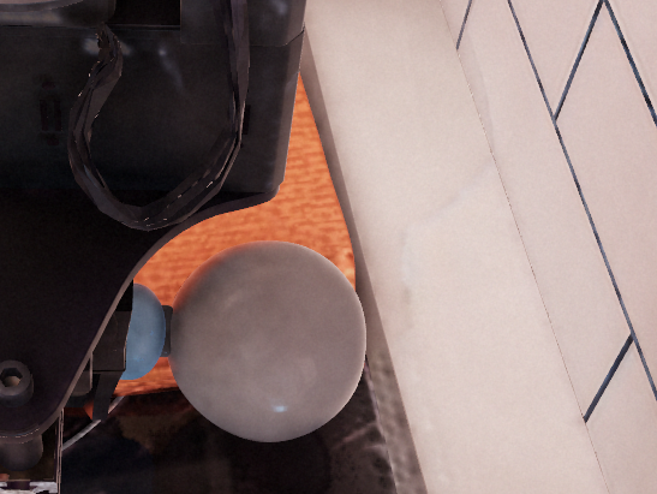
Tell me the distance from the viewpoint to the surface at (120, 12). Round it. 18cm
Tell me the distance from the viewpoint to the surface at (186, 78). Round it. 19cm
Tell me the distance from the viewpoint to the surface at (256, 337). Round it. 25cm
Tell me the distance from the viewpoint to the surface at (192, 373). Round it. 26cm
